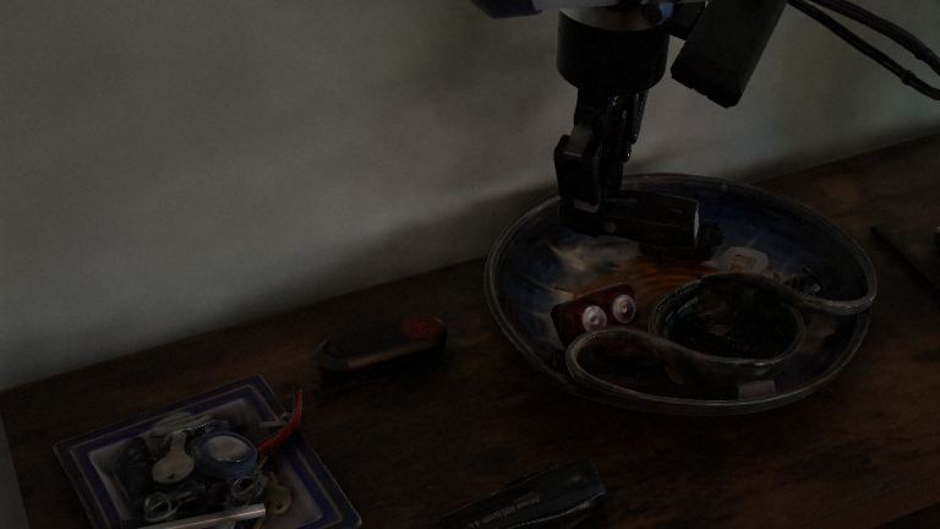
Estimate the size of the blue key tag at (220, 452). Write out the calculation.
Actual size ≈ 3.8 cm
Edges: (202, 436), (246, 475)
Size in pixels = √((246 - 202)² + (475 - 436)²) = 59 px
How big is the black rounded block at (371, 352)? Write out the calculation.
Actual size ≈ 9.6 cm
Edges: (318, 370), (446, 329)
Size in pixels = √((446 - 318)² + (370 - 329)²) = 134 px
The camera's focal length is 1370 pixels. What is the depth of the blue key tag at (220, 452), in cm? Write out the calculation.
Distance from the camera = focal length · actual size / size in pixels = 1370 · 3.8 / 59 = 88.2 cm
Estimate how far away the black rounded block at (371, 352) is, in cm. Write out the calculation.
Distance from the camera = focal length · actual size / size in pixels = 1370 · 9.6 / 134 = 98.1 cm
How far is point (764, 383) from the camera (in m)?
0.897
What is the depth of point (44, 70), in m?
0.869
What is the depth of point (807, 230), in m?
1.050
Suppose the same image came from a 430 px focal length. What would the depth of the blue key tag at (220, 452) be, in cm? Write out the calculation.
Distance from the camera = focal length · actual size / size in pixels = 430 · 3.8 / 59 = 27.7 cm
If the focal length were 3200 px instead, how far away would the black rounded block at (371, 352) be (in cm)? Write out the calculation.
Distance from the camera = focal length · actual size / size in pixels = 3200 · 9.6 / 134 = 229.3 cm
